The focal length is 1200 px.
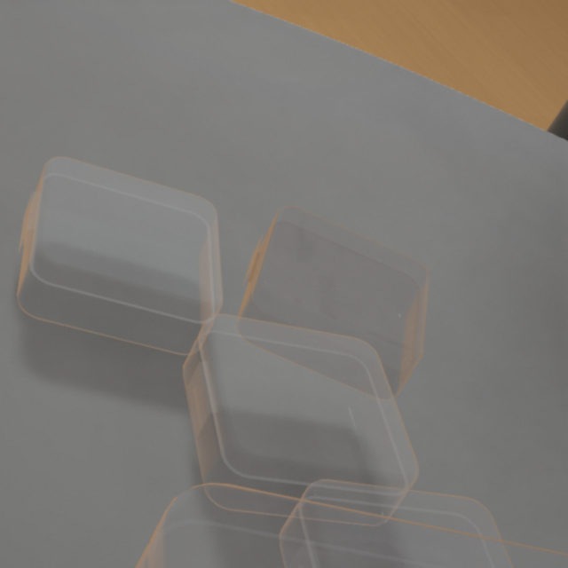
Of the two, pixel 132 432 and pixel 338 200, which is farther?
pixel 338 200

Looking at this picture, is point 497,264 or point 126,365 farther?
point 497,264

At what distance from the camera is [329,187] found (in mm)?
440

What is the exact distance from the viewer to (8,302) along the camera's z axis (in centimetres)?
32.2

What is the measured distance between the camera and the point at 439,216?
45.7cm

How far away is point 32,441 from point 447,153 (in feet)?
0.874

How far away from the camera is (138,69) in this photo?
450 mm

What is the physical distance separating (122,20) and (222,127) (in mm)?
71

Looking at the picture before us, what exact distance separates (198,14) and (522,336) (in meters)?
0.201

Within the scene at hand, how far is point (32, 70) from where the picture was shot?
0.419 m

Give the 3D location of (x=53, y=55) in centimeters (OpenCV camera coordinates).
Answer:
(-8.3, -8.3, 43.3)

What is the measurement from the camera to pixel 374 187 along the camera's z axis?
0.454m

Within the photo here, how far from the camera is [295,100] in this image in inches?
19.02

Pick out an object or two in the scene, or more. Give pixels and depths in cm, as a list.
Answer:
- clear plastic box [134, 278]: 31.7 cm

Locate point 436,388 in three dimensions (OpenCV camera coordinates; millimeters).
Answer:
(47, 32, 371)

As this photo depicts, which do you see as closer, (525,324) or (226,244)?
(226,244)

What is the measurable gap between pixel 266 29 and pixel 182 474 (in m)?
0.276

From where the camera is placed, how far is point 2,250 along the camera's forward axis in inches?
13.30
